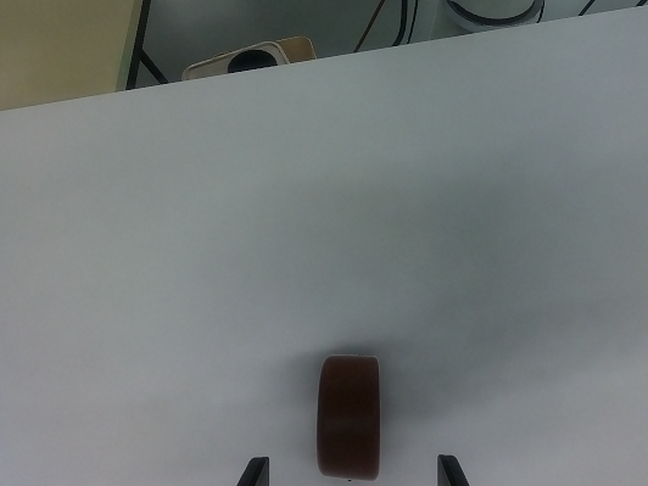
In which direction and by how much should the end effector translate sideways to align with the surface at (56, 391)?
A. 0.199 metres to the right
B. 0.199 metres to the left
B. 0.199 metres to the left
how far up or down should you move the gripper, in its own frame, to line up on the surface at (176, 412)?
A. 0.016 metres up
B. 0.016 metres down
B. 0.016 metres down
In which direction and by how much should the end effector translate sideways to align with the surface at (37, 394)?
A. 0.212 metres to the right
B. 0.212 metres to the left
B. 0.212 metres to the left
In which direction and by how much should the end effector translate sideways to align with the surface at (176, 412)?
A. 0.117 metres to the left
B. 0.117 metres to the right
A. 0.117 metres to the left
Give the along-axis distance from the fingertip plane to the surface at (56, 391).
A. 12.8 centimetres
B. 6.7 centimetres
B. 6.7 centimetres
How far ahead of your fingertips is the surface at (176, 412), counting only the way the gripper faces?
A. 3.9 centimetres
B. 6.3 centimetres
B. 6.3 centimetres
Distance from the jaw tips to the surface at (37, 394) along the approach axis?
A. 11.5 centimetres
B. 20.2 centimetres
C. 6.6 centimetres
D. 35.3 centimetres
C. 6.6 centimetres
